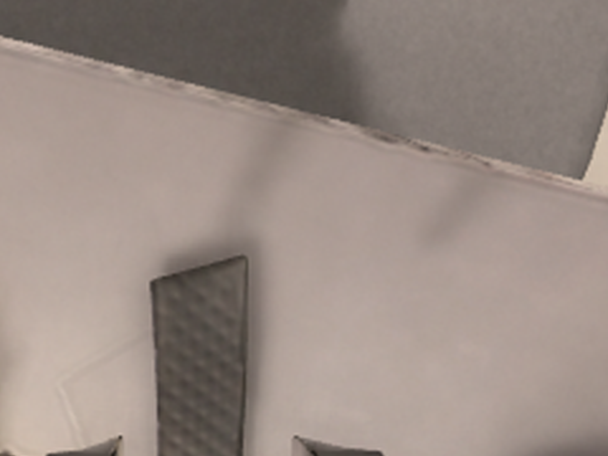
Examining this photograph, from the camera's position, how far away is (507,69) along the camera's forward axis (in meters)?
0.76

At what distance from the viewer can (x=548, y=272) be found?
259 mm

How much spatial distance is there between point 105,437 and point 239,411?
0.03 meters

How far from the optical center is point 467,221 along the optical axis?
255mm

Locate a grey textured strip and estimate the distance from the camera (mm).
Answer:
(191, 300), 246 mm

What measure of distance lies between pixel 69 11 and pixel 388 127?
0.21 metres

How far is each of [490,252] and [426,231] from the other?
0.01 meters

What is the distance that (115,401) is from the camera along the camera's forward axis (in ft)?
0.82

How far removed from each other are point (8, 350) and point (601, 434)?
132 mm

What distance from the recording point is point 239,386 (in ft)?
0.82

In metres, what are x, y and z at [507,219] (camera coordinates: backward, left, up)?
(-0.256, -0.043, 0.002)

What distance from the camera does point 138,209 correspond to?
245 mm

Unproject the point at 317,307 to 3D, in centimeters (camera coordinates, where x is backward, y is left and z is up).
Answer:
(-25.4, -0.3, -1.7)

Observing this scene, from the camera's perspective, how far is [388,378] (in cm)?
25.8

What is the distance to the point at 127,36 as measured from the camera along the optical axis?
2.394 feet
